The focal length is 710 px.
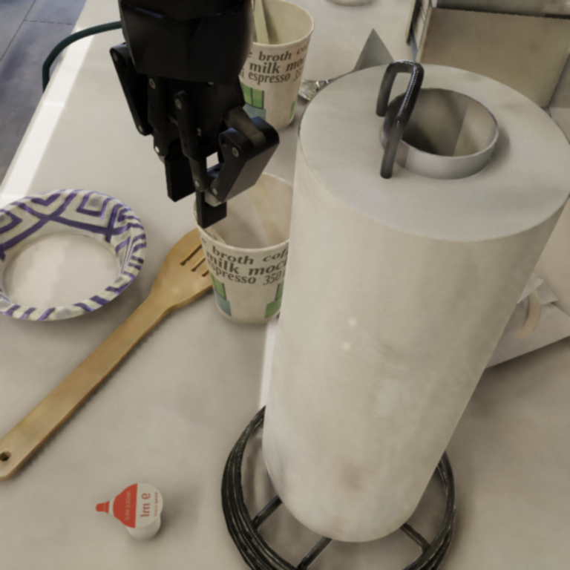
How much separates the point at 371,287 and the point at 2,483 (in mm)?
365

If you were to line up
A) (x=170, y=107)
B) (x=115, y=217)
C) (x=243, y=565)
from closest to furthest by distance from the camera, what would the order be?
1. (x=170, y=107)
2. (x=243, y=565)
3. (x=115, y=217)

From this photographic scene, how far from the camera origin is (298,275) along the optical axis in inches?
11.94

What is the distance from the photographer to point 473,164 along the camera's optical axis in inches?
10.13

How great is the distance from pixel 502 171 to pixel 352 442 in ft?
0.524

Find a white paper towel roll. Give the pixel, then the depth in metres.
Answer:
(378, 378), 0.307 metres

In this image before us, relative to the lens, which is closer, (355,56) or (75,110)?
(75,110)

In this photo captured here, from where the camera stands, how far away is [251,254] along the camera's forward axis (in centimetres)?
51.8

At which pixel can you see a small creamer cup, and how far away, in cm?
[140, 519], 46.2 cm

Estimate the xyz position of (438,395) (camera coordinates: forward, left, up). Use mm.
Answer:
(321, -70, -50)

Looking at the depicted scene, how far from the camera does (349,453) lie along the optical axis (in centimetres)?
36.4

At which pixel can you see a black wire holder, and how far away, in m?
(236, 503), 0.486 m

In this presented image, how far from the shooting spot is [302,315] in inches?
12.39

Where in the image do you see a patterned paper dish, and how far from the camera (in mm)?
(93, 262), 643 mm

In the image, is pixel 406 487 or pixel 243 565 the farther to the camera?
pixel 243 565

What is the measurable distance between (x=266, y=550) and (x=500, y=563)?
0.547 ft

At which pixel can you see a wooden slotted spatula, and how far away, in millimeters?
(21, 439), 521 millimeters

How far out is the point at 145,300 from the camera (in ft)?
2.001

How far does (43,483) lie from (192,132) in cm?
27.9

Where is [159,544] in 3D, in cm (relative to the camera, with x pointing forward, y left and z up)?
(48.5, 8.7, -17.8)

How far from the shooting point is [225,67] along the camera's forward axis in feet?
1.235

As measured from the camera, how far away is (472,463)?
0.537 m
